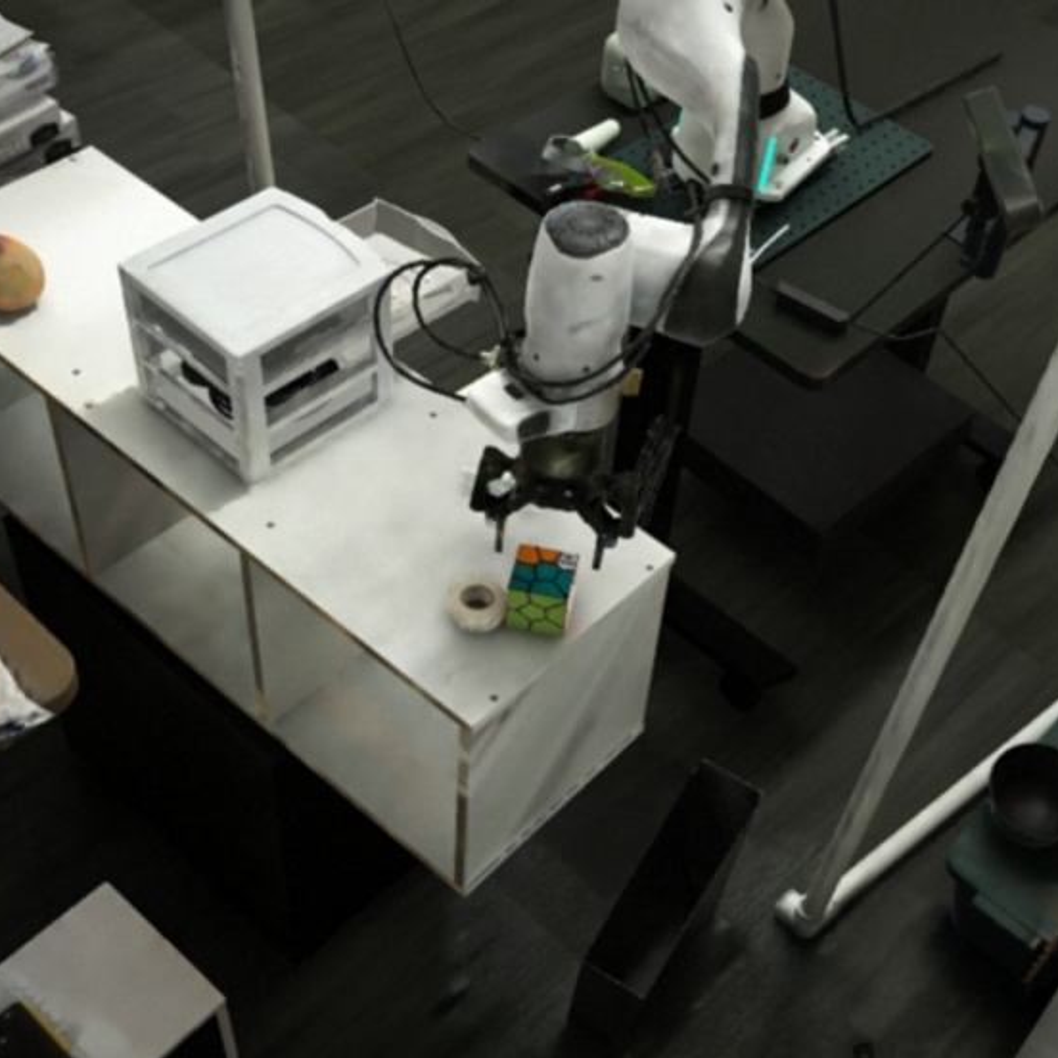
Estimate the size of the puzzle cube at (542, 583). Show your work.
Physical size: about 7.9 cm
Edge pixels: (533, 630), (549, 548)
Size in the image = sqrt((549 - 533)^2 + (630 - 548)^2) = 84 px
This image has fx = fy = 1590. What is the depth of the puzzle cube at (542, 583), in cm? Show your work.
Depth = focal length * physical size / size in the image = 1590 * 7.9 / 84 = 149.5 cm
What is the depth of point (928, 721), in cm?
251.6
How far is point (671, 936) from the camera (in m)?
2.21
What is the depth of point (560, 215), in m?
1.28
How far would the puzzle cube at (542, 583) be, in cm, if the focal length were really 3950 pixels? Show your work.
Depth = focal length * physical size / size in the image = 3950 * 7.9 / 84 = 371.5 cm
